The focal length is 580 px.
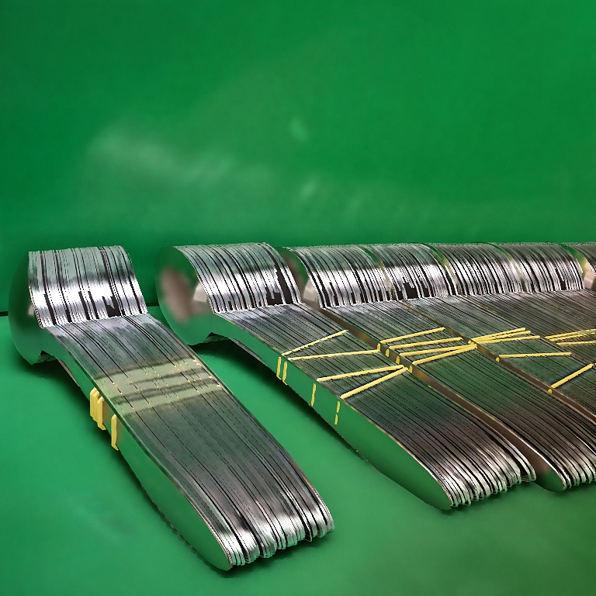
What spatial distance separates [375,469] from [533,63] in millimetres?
291

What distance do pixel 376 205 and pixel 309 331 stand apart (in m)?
0.13

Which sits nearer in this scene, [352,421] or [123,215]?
[352,421]

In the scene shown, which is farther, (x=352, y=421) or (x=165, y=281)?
(x=165, y=281)

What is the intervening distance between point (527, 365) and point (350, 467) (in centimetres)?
9.9

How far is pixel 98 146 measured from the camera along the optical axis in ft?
0.89

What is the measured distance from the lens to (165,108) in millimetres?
279

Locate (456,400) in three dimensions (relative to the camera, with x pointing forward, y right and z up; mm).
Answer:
(216, 59, -38)

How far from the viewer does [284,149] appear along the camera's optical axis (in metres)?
0.31

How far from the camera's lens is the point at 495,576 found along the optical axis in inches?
6.07

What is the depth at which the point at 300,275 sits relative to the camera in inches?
10.74

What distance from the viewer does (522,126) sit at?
0.38 metres

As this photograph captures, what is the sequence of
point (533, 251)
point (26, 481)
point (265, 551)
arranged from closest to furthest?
point (265, 551), point (26, 481), point (533, 251)

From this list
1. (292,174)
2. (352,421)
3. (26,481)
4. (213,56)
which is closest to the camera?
(26,481)

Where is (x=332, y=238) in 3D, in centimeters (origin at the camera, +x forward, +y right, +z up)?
(34.2, 2.0, 3.5)

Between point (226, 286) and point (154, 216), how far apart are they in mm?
68

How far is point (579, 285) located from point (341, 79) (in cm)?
18.0

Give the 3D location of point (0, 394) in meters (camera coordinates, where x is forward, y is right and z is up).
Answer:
(0.213, -0.109, -0.035)

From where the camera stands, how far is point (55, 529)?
0.15 m

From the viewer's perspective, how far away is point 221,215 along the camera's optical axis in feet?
1.01

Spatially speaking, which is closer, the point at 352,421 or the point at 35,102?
the point at 352,421

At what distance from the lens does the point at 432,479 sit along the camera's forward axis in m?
0.18

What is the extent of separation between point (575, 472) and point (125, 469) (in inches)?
5.75
